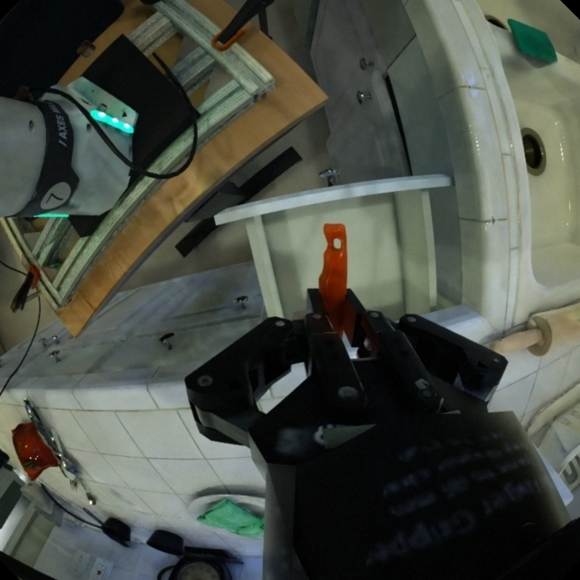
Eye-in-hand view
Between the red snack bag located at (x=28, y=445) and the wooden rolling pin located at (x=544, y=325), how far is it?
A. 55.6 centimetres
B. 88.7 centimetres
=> B.
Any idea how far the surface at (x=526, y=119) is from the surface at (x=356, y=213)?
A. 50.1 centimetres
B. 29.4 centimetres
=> A.
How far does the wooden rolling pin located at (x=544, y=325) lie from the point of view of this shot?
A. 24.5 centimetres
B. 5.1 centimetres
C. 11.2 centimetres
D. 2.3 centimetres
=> A.
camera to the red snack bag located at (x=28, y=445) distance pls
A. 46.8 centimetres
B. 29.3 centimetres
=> B.
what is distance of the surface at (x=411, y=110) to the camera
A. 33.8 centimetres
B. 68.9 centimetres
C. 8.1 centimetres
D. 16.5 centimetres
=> A.
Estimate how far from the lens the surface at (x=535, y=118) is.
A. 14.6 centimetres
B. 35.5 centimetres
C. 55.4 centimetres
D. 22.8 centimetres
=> B.
